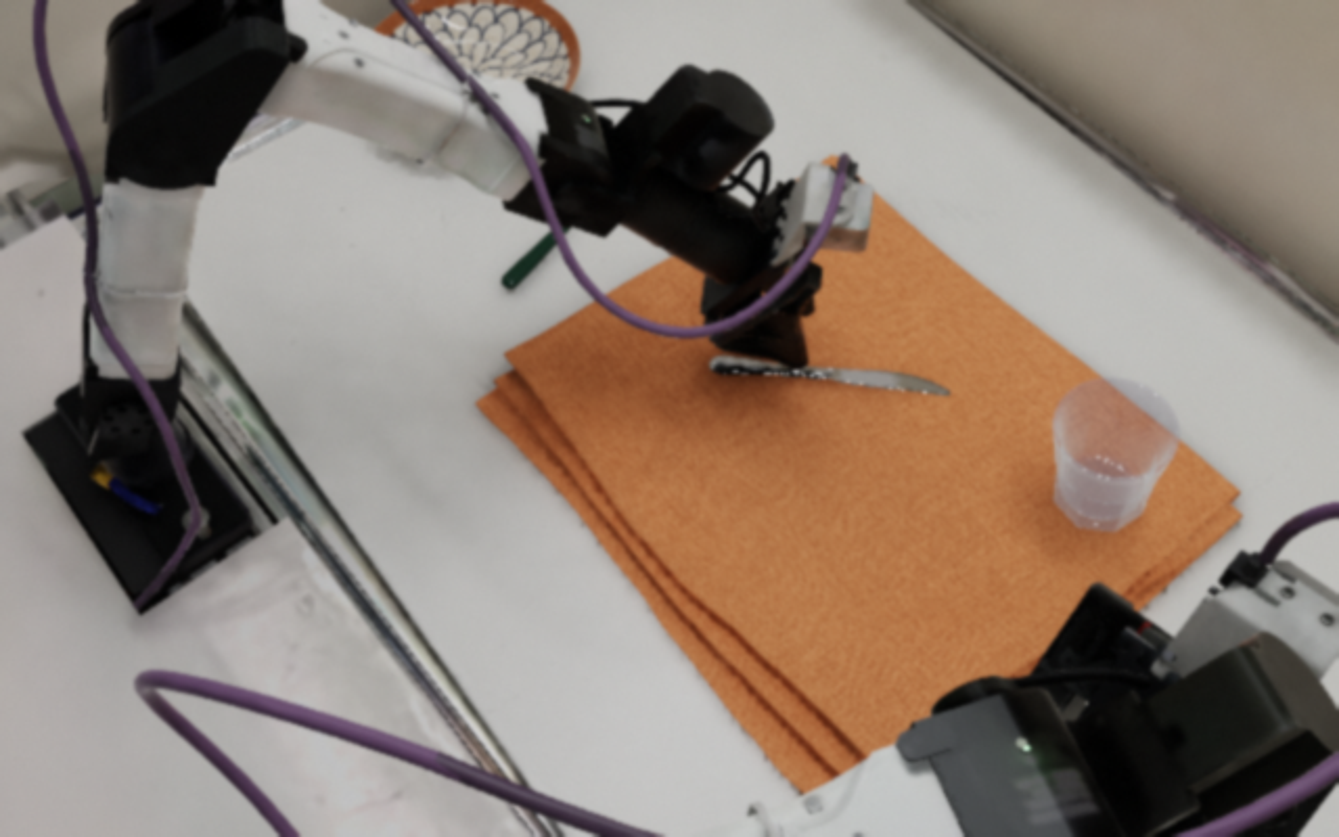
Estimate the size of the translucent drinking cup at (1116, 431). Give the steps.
Real span ≈ 11.3 cm
Endpoints: (1116, 376), (1116, 530)
Span in pixels = 530 - 376 = 154 px
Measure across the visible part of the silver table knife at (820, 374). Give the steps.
Real span ≈ 18.1 cm
Endpoints: (709, 364), (941, 385)
Span in pixels = √((941 - 709)² + (385 - 364)²) = 233 px
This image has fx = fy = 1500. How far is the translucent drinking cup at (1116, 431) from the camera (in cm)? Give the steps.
Depth = focal length · real span / span in pixels = 1500 · 11.3 / 154 = 110.1 cm
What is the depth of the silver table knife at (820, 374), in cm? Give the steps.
Depth = focal length · real span / span in pixels = 1500 · 18.1 / 233 = 116.5 cm
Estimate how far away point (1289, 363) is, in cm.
116.6
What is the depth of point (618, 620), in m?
1.069
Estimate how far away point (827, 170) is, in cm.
100.1
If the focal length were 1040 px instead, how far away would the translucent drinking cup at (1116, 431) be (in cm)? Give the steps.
Depth = focal length · real span / span in pixels = 1040 · 11.3 / 154 = 76.3 cm
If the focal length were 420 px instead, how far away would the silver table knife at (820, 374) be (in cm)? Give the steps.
Depth = focal length · real span / span in pixels = 420 · 18.1 / 233 = 32.6 cm
